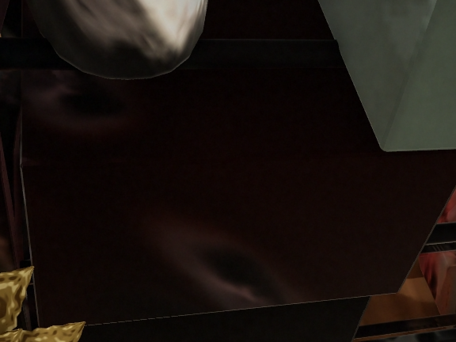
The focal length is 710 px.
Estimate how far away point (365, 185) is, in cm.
35.0
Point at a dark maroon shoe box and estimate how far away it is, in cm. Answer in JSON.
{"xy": [99, 255], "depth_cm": 34.2}
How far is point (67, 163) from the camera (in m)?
0.29
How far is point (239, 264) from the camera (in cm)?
37.5
